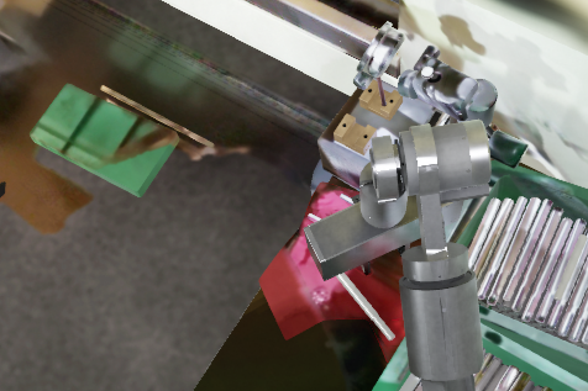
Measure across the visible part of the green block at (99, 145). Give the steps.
True size ≈ 14.5 cm
Edges: (87, 169), (119, 107)
Size in pixels = √((119 − 87)² + (169 − 107)²) = 70 px
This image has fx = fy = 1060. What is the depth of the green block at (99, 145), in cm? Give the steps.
Depth = focal length × true size ÷ size in pixels = 1060 × 14.5 ÷ 70 = 219.6 cm
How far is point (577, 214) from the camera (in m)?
1.281
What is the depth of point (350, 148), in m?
1.364
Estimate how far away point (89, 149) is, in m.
2.146
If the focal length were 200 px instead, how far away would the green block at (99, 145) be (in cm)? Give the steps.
Depth = focal length × true size ÷ size in pixels = 200 × 14.5 ÷ 70 = 41.4 cm
